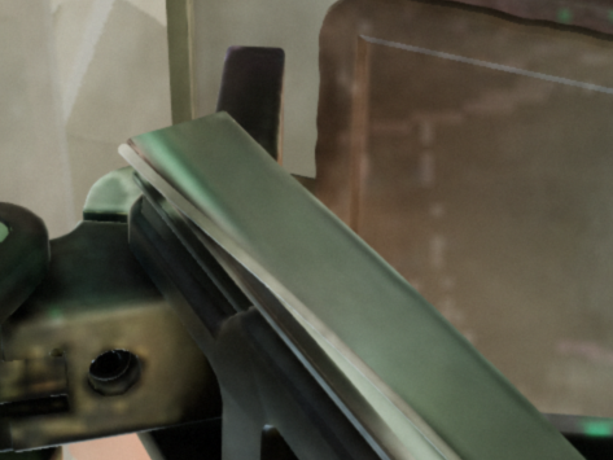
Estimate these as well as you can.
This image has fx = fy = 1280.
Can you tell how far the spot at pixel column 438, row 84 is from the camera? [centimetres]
about 15.1 centimetres

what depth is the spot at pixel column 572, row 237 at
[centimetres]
about 15.3 centimetres

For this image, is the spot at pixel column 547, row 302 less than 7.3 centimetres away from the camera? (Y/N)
N

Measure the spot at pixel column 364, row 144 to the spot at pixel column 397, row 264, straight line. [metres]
about 0.017 metres

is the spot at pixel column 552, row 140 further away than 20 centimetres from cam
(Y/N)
N

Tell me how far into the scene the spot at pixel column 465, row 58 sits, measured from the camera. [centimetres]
about 14.7 centimetres

